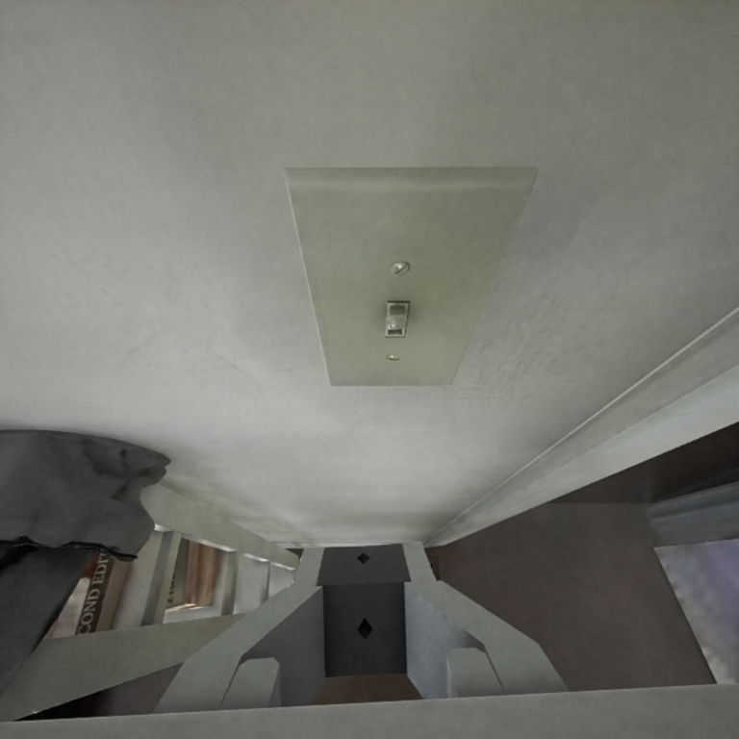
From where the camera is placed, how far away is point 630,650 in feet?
3.166

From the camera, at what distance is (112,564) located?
1.221 ft

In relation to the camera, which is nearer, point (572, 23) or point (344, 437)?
point (572, 23)

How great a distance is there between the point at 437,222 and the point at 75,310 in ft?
0.562

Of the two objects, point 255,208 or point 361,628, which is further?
point 255,208

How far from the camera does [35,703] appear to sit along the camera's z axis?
0.234 meters

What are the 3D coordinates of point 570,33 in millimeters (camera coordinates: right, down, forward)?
(47, -79, 73)

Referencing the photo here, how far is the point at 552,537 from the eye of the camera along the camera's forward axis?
1.139m

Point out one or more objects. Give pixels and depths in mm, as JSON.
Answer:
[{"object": "light switch", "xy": [412, 257], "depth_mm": 118}, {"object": "thick book", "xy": [205, 578], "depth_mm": 554}]

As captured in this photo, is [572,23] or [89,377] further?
[89,377]

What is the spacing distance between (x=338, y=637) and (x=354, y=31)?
13.3cm

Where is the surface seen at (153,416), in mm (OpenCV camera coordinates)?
(-171, 37, 247)

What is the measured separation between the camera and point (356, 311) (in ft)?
0.465

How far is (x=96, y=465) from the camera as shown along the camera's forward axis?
27.5cm

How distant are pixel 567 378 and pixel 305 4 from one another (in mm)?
209

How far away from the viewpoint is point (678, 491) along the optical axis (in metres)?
1.223

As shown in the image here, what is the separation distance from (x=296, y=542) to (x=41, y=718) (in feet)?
2.180

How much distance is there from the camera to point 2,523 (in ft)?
0.742
